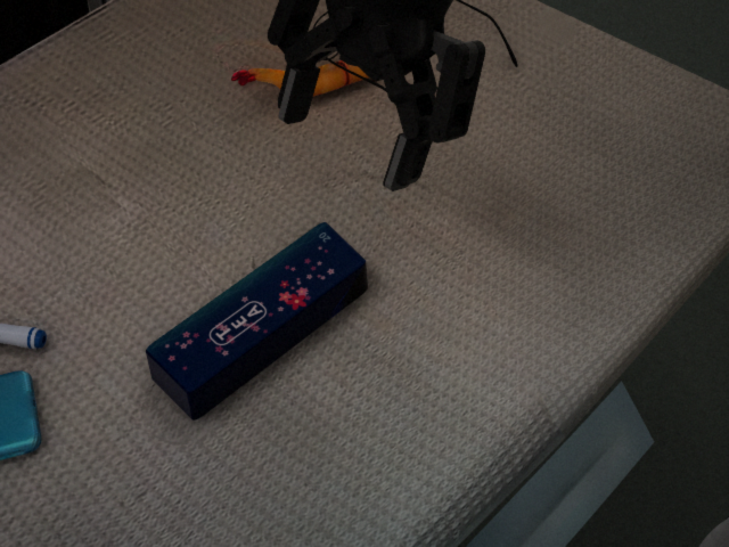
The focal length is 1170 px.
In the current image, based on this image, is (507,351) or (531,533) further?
(531,533)

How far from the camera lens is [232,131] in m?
1.00

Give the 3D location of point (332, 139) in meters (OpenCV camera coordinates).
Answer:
(-0.027, -0.113, 0.991)

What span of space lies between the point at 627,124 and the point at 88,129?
0.46m

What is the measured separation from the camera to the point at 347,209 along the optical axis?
934mm

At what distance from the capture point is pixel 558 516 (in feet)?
4.94

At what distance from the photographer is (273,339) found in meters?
0.81

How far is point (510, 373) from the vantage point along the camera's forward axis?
0.82m

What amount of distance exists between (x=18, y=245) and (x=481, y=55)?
419 millimetres

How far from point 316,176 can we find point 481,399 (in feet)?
0.84

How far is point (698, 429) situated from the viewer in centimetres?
160.0

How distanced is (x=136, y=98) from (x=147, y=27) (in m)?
0.10

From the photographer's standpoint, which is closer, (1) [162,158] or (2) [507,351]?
(2) [507,351]

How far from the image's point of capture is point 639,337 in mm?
849

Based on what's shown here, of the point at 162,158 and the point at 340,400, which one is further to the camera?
the point at 162,158

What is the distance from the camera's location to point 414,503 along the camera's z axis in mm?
750

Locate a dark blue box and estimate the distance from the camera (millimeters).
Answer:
[292,307], 819 millimeters

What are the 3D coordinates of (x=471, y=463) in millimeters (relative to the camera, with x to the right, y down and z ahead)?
(70, 125, 770)
